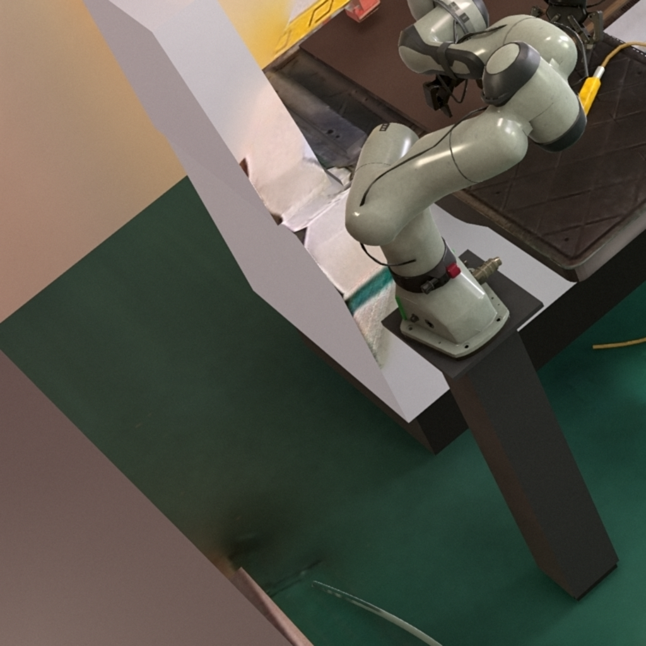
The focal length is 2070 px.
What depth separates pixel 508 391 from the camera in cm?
402.0

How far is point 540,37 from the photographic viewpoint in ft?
11.776

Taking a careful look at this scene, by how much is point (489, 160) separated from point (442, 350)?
0.470 meters

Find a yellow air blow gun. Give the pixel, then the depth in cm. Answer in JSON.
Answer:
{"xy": [588, 95], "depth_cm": 418.1}

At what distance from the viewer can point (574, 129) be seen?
11.692ft

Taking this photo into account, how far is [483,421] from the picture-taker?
4.072 meters

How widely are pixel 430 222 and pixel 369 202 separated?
190 millimetres

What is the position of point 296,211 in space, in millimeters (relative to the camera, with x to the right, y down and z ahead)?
(-55, -234, 4336)

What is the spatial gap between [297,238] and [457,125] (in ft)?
2.724

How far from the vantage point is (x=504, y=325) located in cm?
386.1

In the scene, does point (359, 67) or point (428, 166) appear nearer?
point (428, 166)

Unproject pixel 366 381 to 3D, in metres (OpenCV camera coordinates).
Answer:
(0.100, 0.134, 4.706)

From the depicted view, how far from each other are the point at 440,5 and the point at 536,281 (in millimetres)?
950

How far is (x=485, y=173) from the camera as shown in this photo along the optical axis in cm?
355.1

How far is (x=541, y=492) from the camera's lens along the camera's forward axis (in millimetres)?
4230

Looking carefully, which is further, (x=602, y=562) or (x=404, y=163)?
(x=602, y=562)

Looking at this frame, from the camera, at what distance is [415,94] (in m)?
4.387

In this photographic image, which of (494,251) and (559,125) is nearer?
(559,125)
